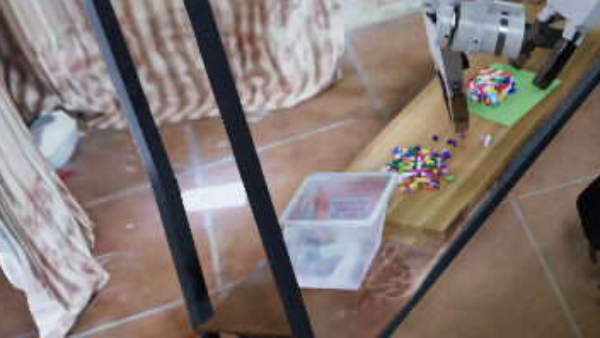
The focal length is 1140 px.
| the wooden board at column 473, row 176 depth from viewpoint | 8 feet |
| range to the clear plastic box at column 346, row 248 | 7 feet |
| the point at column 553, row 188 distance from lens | 10 feet |
